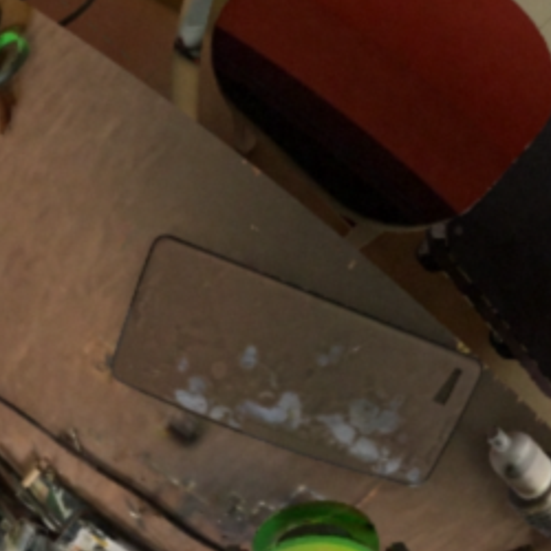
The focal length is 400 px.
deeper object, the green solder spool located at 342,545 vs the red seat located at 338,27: The red seat.
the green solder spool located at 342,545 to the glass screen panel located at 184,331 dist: 10.7 cm.
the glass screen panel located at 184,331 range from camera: 16.8 cm.
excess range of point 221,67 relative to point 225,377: 22.6 cm.
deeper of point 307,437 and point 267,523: Point 307,437.
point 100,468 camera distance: 17.7 cm.
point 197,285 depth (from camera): 16.6 cm.
